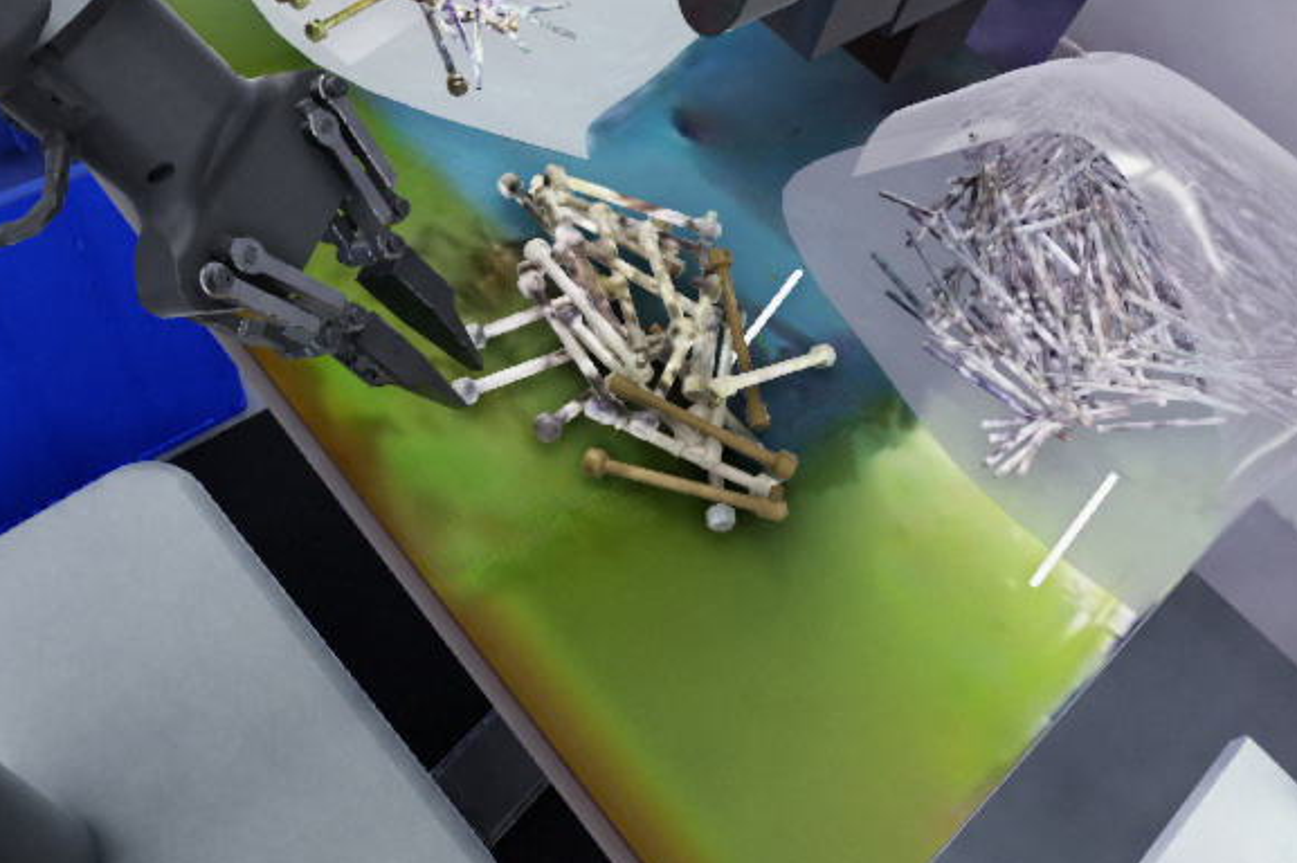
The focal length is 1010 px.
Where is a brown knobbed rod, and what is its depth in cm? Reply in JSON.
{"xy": [592, 461], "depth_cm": 40.8}
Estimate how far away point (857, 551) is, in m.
0.42
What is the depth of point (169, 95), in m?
0.27
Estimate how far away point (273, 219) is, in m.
0.31
